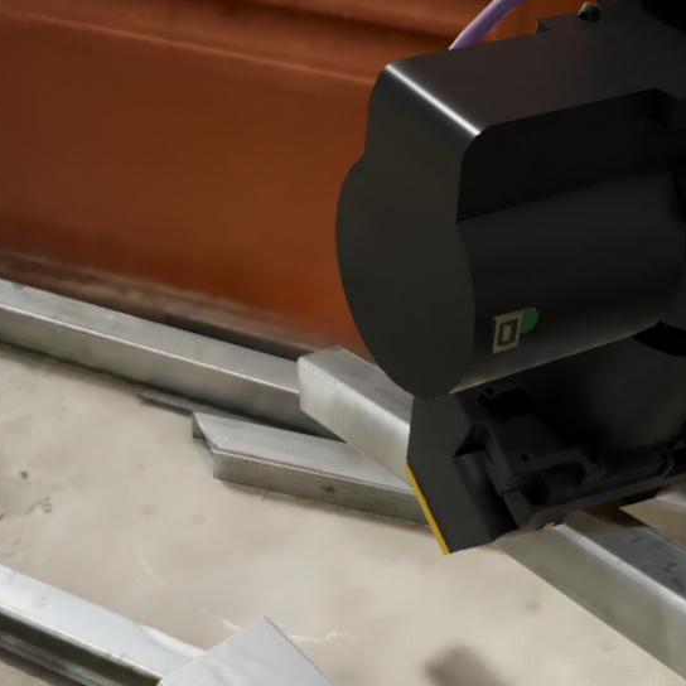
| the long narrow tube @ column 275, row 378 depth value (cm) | 76.0 |
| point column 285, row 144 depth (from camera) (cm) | 73.9 |
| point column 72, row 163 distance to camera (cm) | 80.8 |
